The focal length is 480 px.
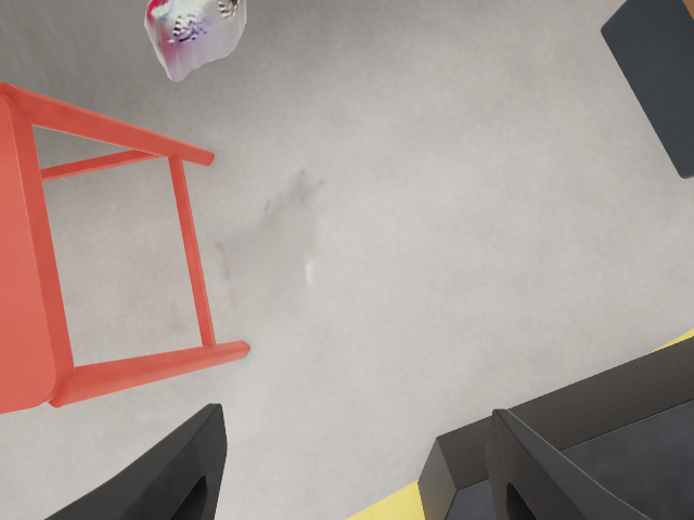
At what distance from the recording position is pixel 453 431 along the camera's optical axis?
0.841 m

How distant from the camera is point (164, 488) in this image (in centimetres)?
7.7

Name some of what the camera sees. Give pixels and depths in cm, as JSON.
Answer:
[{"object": "red plastic stool", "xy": [24, 244], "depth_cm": 44.6}]

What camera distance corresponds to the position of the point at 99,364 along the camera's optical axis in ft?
1.679

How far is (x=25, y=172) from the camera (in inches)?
17.88

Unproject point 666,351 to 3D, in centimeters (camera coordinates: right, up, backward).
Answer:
(53.7, -15.4, -81.2)

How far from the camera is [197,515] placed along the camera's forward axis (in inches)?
3.68

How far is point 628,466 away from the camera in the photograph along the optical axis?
63.0cm

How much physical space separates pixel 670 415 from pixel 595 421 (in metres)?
0.090

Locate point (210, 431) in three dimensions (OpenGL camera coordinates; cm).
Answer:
(-2.8, -3.5, -9.8)

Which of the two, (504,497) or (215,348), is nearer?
(504,497)

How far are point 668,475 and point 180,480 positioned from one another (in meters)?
0.744

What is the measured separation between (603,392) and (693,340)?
203 millimetres

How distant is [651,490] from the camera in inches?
24.71

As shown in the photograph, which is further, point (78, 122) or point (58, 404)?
point (78, 122)

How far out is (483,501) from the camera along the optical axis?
63.9cm

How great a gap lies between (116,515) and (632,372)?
887 mm
